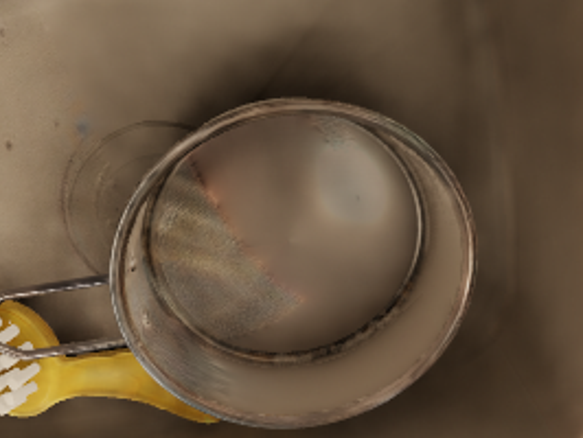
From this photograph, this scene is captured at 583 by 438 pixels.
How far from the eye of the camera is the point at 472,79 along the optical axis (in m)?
0.169

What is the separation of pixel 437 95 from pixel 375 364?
84 mm

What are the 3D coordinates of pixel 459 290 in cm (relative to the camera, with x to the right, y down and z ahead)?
(4.7, 2.0, 16.1)

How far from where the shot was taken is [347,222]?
179 mm

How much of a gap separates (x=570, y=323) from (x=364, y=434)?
0.246ft

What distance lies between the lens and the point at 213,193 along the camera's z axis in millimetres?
170

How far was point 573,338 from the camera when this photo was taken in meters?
0.154

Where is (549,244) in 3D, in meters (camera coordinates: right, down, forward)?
(0.075, 0.007, 0.161)

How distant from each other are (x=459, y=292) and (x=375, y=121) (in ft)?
0.184

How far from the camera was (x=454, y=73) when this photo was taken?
0.549 feet

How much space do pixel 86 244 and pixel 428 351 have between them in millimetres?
109

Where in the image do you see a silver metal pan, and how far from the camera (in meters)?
(279, 222), 0.177 meters

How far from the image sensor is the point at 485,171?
0.181 m

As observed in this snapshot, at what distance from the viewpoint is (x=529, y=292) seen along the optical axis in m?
0.183

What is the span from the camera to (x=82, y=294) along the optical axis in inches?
7.16
